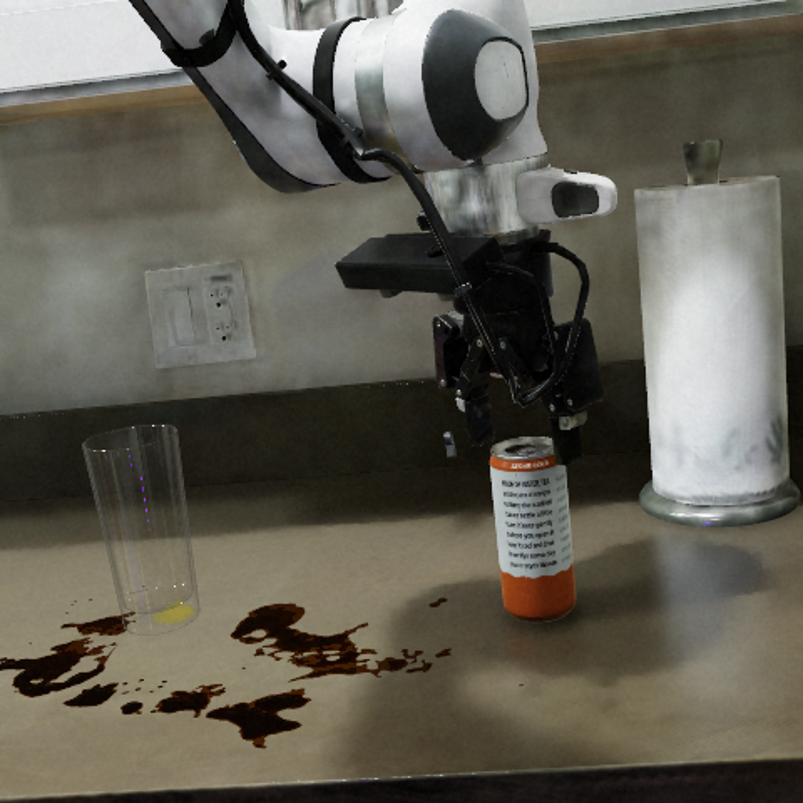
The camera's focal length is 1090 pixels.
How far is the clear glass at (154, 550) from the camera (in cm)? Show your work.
True span ≈ 17.2 cm
Endpoints: (127, 427), (173, 630)
Apparent span = √((173 - 127)² + (630 - 427)²) = 208 px
Distance from the camera = focal length × true span / apparent span = 1090 × 17.2 / 208 = 90.1 cm
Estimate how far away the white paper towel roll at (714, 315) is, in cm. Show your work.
True span ≈ 28.5 cm
Endpoints: (706, 184), (726, 504)
Apparent span = √((726 - 706)² + (504 - 184)²) = 321 px
Distance from the camera = focal length × true span / apparent span = 1090 × 28.5 / 321 = 96.8 cm
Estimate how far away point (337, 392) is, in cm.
124.7
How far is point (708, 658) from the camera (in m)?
0.753
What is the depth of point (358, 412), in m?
1.251
